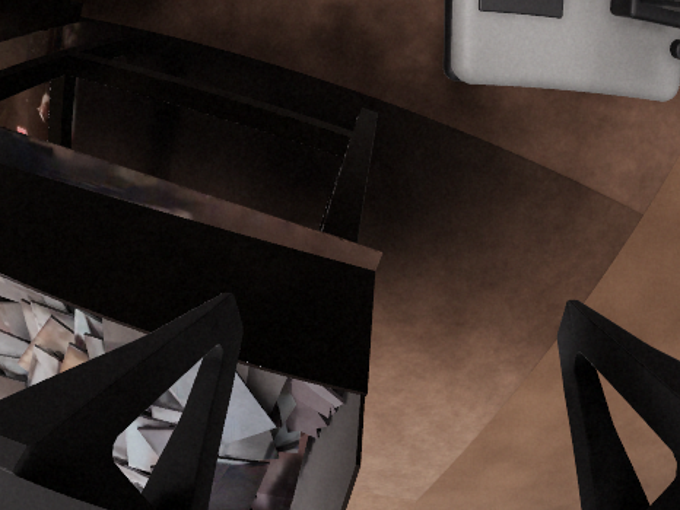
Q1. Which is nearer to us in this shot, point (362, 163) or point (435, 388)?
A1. point (362, 163)

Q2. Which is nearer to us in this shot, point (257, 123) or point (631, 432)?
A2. point (257, 123)

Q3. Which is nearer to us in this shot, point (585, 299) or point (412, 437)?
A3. point (585, 299)

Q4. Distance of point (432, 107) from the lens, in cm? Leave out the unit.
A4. 92.7

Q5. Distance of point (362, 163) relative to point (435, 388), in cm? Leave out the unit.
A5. 97.4

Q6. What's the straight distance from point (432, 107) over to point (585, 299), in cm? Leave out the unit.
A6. 72.1

